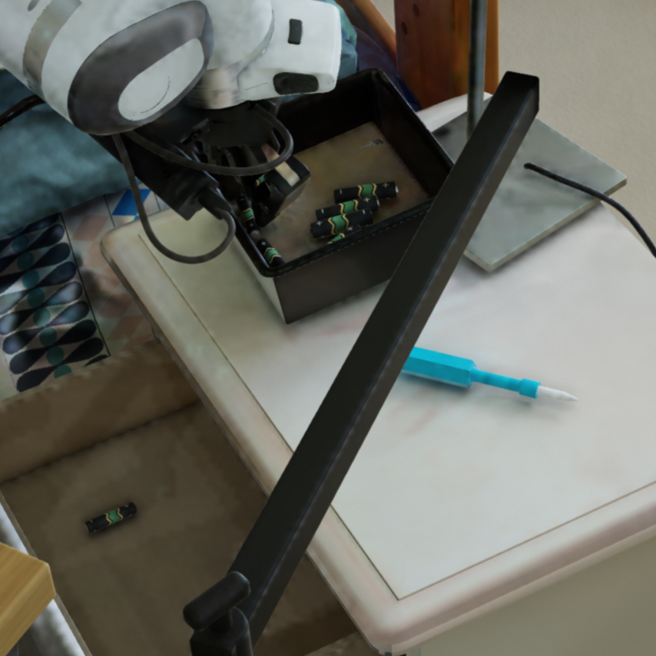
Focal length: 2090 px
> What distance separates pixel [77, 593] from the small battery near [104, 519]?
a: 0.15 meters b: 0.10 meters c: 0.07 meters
c
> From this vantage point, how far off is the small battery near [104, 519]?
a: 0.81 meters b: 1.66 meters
b
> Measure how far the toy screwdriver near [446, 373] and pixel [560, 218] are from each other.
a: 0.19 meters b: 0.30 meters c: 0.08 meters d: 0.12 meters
a
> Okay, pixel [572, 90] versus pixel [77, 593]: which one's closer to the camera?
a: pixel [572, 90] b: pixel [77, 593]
b
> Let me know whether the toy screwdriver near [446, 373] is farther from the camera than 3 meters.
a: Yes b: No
b
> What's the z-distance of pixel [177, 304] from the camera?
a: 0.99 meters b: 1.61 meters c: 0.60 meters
b
